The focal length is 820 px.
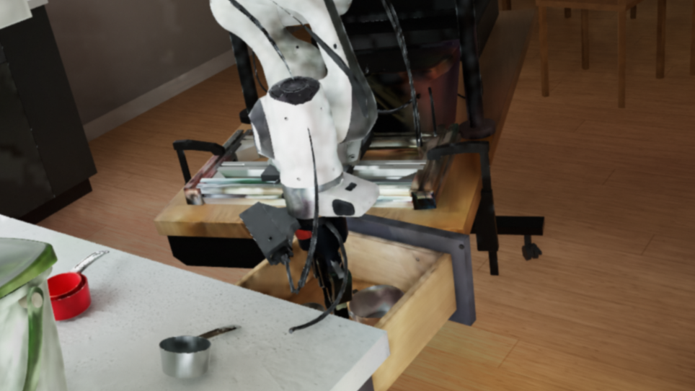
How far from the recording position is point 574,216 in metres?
2.920

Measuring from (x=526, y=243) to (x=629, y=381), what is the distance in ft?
2.156

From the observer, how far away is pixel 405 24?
214.6 centimetres

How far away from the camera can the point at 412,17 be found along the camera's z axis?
7.164 ft

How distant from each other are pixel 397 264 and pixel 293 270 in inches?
6.96

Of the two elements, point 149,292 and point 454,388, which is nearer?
point 149,292

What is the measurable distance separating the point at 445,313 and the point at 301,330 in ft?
1.056

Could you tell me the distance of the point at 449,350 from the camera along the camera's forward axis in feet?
7.762

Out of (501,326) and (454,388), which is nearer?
(454,388)

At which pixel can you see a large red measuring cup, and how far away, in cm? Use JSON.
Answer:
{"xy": [65, 305], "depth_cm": 109.6}

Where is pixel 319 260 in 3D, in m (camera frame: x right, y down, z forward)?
(-0.039, 0.092, 1.166)

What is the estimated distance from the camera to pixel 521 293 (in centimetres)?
256.3

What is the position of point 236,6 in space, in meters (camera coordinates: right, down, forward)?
(-0.154, -0.262, 1.140)

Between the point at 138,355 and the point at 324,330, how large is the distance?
236 millimetres

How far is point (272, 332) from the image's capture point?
1023 mm

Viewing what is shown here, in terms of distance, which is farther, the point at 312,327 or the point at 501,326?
the point at 501,326

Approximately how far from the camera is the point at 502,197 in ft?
10.209

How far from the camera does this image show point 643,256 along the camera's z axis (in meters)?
2.645
